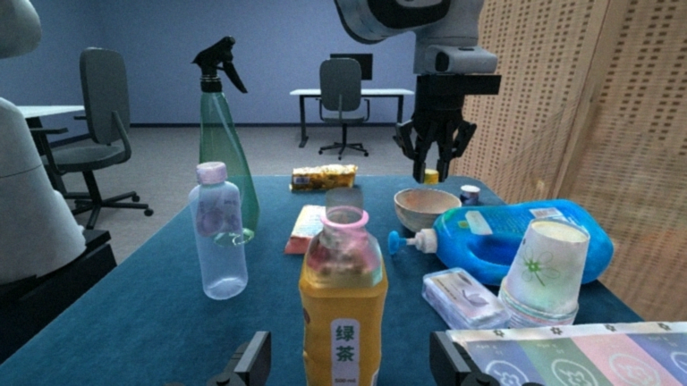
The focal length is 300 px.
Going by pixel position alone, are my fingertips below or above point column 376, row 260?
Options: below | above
below
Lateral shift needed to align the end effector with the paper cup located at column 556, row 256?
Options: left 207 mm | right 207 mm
right 207 mm
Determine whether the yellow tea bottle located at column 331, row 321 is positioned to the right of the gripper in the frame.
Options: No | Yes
No
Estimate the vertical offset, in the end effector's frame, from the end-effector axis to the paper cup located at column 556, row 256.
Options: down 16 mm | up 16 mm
up 16 mm
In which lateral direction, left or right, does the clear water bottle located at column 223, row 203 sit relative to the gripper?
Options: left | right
left
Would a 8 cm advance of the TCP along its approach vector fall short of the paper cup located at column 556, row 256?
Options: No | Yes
Yes
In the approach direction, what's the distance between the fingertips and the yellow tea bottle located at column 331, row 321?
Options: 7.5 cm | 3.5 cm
3.5 cm
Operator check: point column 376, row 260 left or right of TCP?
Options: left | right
right
